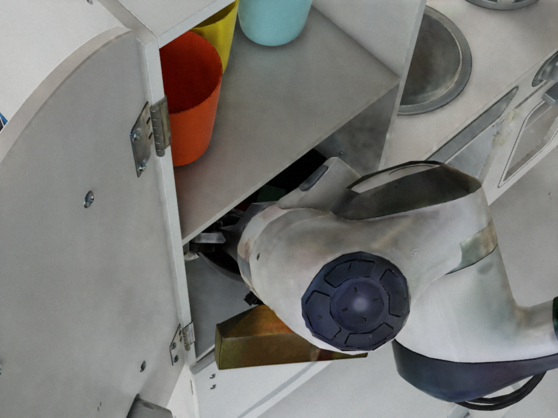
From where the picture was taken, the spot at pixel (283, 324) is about 73cm away.
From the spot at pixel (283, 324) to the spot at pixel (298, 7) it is 26cm.
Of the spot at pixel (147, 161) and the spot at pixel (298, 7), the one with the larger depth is the spot at pixel (298, 7).
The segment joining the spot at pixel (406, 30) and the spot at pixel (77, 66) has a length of 36cm.
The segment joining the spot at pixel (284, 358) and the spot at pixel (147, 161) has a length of 28cm.
